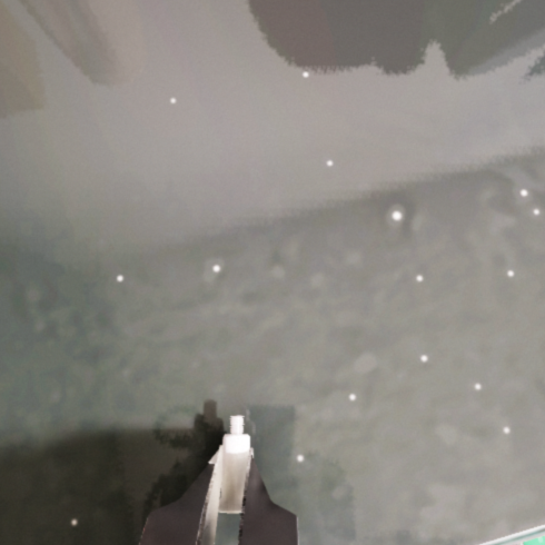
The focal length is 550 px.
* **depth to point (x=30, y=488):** 16.3 centimeters
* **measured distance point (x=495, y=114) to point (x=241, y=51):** 8.6 centimeters
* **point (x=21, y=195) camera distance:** 17.6 centimeters
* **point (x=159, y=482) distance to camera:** 16.3 centimeters
